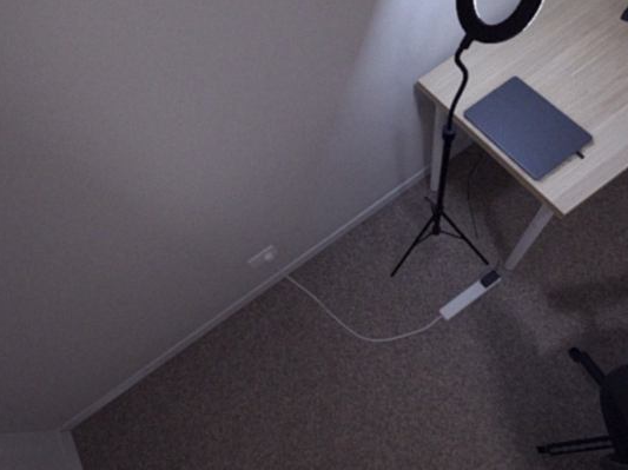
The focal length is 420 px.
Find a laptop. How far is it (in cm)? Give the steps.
Position in the image: (517, 130)
Edges: (490, 92), (565, 160)
Span in pixels = sqrt((565 - 490)**2 + (160 - 92)**2) = 101 px
Real span ~ 29.9 cm
Depth = focal length * real span / span in pixels = 420 * 29.9 / 101 = 124.3 cm
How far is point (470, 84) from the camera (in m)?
1.310
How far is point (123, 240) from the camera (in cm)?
116.6
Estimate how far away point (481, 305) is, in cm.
176.3
